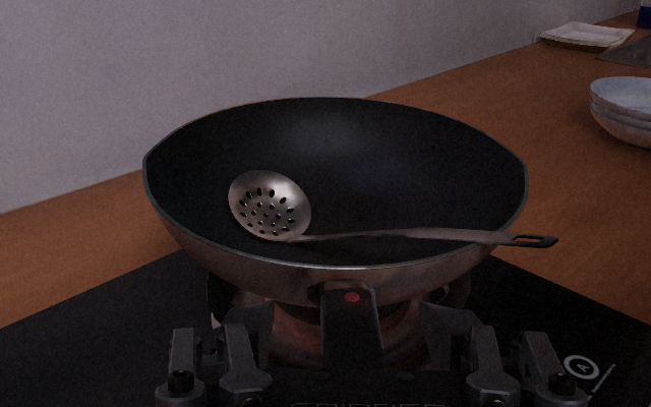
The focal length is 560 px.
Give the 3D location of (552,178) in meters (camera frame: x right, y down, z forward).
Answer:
(0.298, -0.033, 0.739)

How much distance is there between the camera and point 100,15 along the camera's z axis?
25.36 inches

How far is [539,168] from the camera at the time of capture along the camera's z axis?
2.515 feet

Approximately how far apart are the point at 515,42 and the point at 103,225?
1.119 meters

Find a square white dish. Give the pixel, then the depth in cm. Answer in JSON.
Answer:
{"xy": [595, 32], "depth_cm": 151.4}

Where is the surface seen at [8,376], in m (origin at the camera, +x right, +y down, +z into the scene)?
(-0.232, 0.127, 0.412)

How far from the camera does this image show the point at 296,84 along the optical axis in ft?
2.954

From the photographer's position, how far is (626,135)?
0.816m

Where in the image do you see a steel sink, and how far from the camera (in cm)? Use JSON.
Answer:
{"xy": [622, 56], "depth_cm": 132.8}

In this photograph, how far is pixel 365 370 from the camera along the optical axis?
0.452 ft

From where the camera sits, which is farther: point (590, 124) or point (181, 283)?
point (590, 124)

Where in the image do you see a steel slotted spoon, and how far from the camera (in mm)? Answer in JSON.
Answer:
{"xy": [301, 216], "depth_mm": 496}

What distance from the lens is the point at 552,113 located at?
96.9cm

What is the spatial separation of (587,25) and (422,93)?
0.756m

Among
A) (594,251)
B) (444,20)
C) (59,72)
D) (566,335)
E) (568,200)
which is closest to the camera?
(566,335)

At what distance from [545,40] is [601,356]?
1149 mm

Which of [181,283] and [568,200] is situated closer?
[181,283]

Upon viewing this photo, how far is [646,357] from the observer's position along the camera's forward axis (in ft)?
1.436

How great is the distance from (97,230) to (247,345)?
0.525m

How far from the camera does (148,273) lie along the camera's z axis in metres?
0.528

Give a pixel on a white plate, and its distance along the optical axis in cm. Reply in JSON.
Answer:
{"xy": [631, 92], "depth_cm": 92.6}
